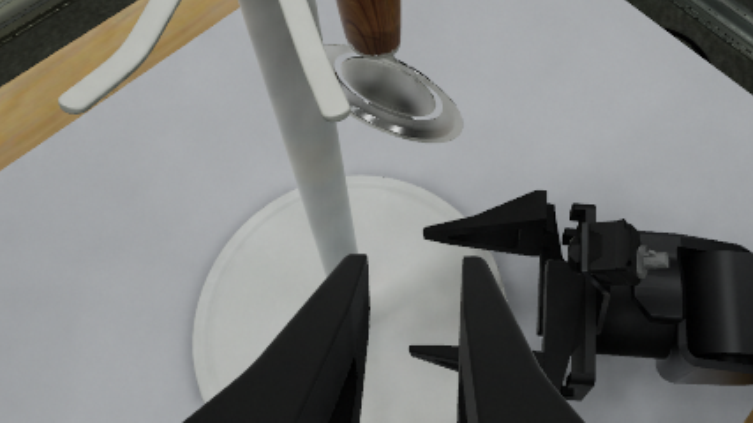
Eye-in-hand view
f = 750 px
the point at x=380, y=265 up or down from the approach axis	down
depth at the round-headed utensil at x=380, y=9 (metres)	0.24
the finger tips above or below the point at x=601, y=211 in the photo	below
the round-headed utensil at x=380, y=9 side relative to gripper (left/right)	left
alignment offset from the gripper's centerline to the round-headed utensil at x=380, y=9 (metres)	left: 0.02, down: 0.02
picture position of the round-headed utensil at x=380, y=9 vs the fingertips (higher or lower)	higher
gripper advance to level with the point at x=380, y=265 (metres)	0.31
